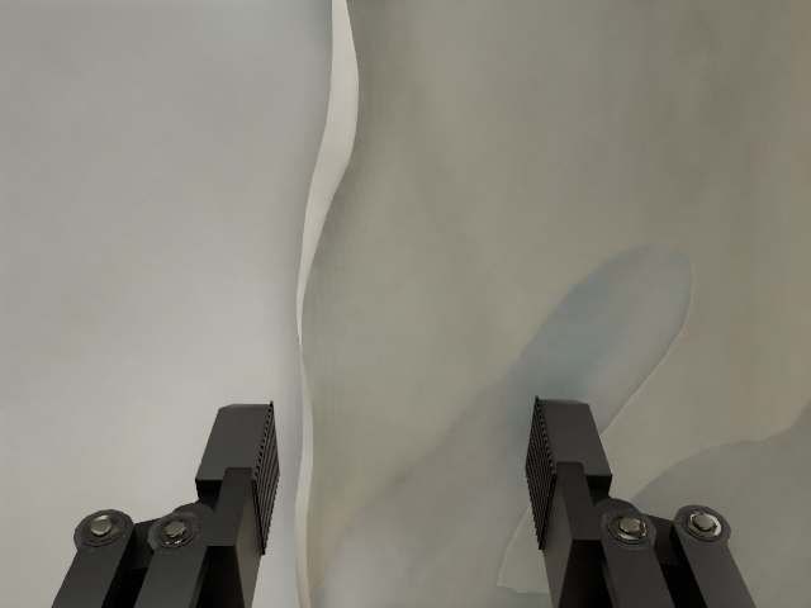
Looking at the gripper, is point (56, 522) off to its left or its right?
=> Left.
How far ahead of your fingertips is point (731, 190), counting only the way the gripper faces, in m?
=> Point (731, 190): 0.058 m.
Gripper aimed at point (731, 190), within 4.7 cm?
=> no
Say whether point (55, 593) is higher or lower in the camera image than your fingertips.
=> Point (55, 593) is lower in the camera image.
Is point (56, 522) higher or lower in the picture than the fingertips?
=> Point (56, 522) is lower in the picture.
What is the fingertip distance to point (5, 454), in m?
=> roughly 0.113 m
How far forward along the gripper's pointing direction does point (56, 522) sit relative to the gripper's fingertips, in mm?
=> Approximately 29 mm.
